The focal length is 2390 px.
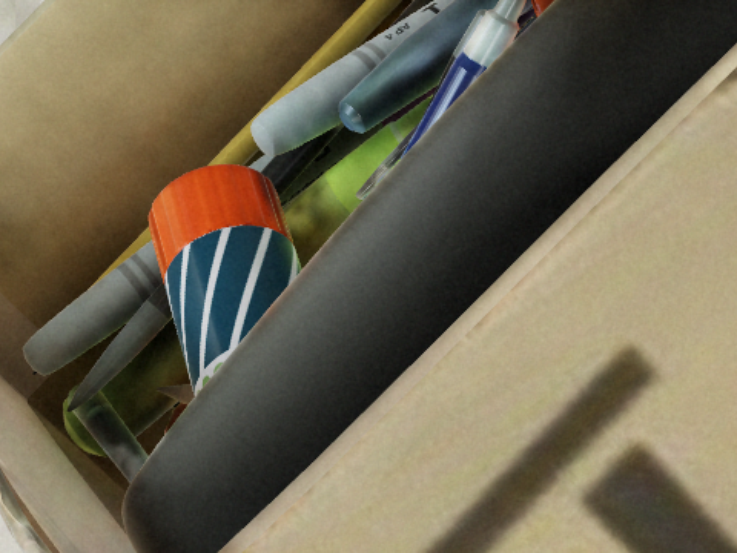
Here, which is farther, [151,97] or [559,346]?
[151,97]

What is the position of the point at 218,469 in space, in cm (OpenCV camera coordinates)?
(-2.3, 2.9, 36.2)

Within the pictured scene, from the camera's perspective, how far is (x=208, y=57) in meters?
0.50

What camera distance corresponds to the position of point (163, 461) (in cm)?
37.5

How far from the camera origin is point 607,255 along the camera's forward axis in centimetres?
31.4

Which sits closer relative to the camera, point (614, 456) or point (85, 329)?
point (614, 456)

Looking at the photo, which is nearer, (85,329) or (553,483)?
(553,483)

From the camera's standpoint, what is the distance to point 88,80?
0.49 metres

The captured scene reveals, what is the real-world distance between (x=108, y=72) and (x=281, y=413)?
0.15 meters

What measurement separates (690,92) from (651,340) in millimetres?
34

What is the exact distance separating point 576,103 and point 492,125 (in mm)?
16

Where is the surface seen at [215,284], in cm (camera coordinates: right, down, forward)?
(-2.8, 0.2, 43.4)

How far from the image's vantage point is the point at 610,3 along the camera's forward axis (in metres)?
0.38

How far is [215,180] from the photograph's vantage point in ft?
1.47

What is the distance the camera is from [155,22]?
0.49 metres

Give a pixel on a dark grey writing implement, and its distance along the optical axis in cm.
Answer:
[132,338], 47.5 cm

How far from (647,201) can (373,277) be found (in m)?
0.07

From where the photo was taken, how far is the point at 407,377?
1.016 ft
